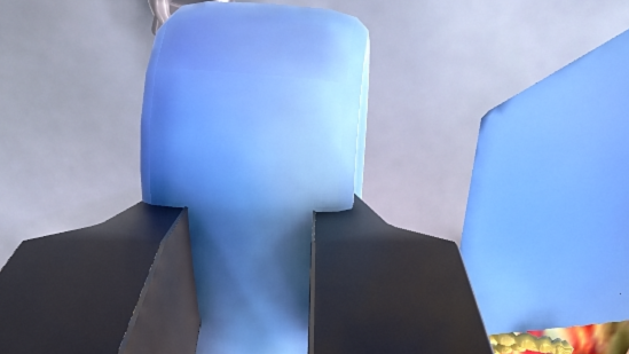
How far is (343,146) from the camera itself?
0.076m

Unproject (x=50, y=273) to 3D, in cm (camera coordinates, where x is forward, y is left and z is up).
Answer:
(6.3, 2.0, -0.7)

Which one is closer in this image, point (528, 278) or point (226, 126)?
point (226, 126)

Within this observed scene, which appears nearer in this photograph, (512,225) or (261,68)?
(261,68)

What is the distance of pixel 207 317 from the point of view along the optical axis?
8.8 centimetres

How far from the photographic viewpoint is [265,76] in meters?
0.076

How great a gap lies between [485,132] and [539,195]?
15 millimetres

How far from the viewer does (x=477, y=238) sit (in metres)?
0.112

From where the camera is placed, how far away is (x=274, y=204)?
7.8 centimetres

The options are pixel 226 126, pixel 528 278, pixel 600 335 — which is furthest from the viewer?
pixel 600 335

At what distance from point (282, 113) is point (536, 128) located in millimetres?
37

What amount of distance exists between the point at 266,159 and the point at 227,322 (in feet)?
0.069

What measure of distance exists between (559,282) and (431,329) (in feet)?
0.233

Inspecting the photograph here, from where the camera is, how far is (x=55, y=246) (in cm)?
6.7

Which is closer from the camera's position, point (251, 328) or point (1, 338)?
point (1, 338)

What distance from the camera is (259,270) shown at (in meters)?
0.082

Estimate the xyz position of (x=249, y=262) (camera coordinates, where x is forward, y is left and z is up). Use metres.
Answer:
(0.081, 0.007, -0.009)

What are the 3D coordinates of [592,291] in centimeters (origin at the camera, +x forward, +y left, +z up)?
(12.3, -4.2, -1.7)

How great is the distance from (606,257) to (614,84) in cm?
3.3

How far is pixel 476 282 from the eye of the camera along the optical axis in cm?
11.9

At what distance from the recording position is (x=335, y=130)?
0.249ft

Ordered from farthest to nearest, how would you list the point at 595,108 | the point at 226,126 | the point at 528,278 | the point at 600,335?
the point at 600,335 → the point at 528,278 → the point at 595,108 → the point at 226,126
